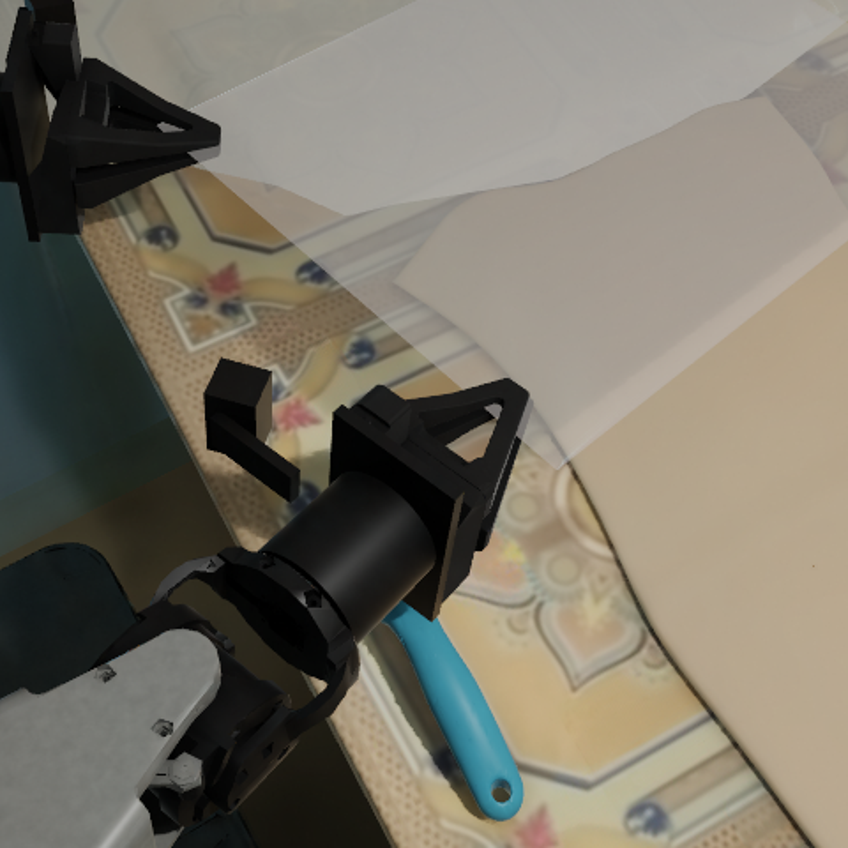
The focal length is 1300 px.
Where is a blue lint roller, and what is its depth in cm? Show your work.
Pixel: (469, 705)
Opposite edges: (434, 720), (483, 695)
Size in pixels = sqrt((483 - 434)**2 + (720 - 695)**2) = 55 px
Actual size ~ 2.7 cm
Depth = focal length * actual size / size in pixels = 1300 * 2.7 / 55 = 63.8 cm
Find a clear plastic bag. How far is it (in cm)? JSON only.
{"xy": [643, 230], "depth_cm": 70.0}
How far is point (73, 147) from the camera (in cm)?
65.8
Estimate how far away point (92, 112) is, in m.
0.68
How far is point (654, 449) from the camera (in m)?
0.73
